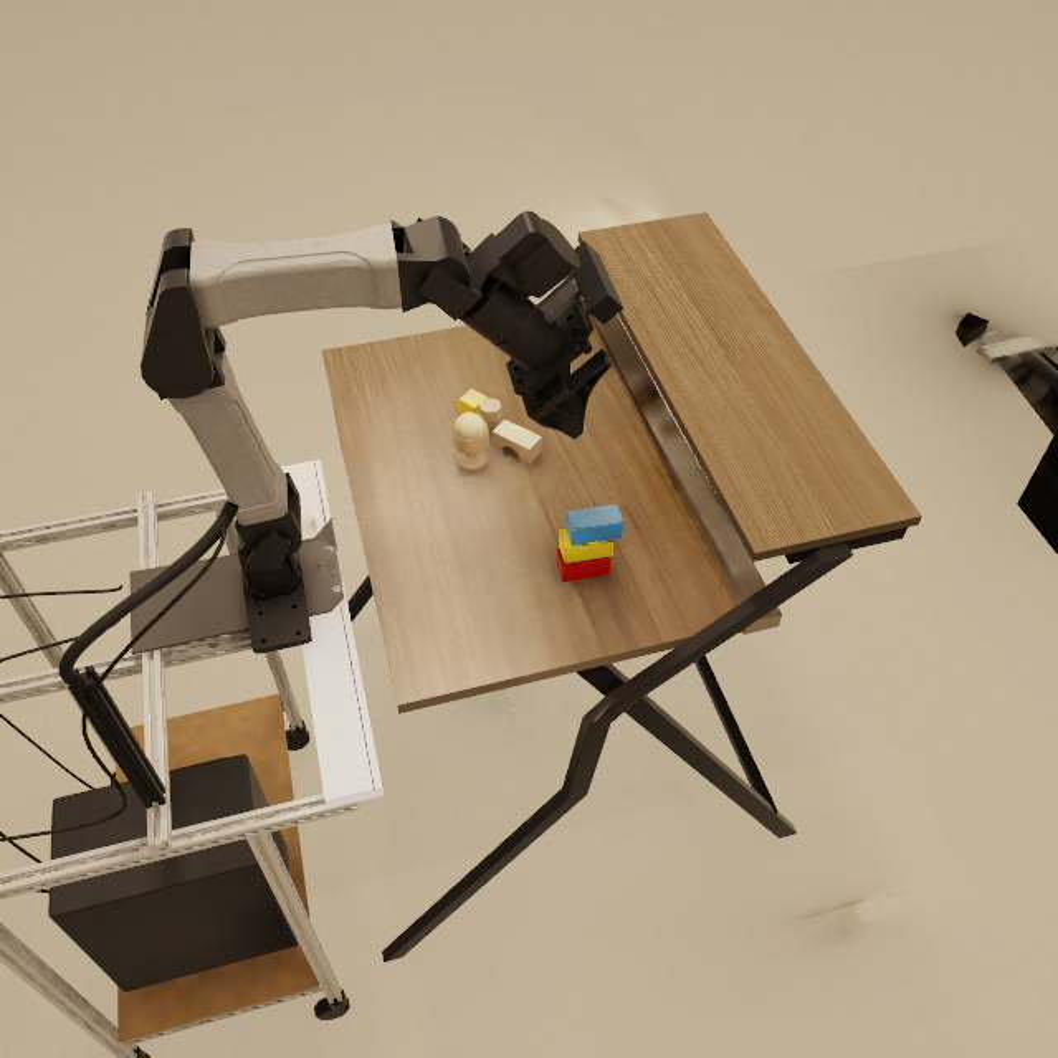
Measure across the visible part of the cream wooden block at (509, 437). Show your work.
Actual size ≈ 7.0 cm
Opposite edges: (493, 429), (540, 453)
Size in the image = √((540 - 493)² + (453 - 429)²) = 53 px
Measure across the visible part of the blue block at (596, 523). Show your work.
Actual size ≈ 6.7 cm
Opposite edges: (565, 528), (622, 520)
Size in the image = √((622 - 565)² + (528 - 520)²) = 58 px
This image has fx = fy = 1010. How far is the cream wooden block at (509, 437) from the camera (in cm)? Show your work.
Depth = focal length × actual size / size in the image = 1010 × 7.0 / 53 = 133.4 cm
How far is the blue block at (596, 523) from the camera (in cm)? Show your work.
Depth = focal length × actual size / size in the image = 1010 × 6.7 / 58 = 116.7 cm
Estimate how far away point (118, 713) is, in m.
0.93
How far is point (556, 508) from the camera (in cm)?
129.9
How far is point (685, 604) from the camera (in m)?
1.20
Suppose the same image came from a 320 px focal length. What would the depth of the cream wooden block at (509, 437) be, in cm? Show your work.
Depth = focal length × actual size / size in the image = 320 × 7.0 / 53 = 42.3 cm
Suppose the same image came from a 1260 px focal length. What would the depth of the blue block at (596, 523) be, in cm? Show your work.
Depth = focal length × actual size / size in the image = 1260 × 6.7 / 58 = 145.6 cm
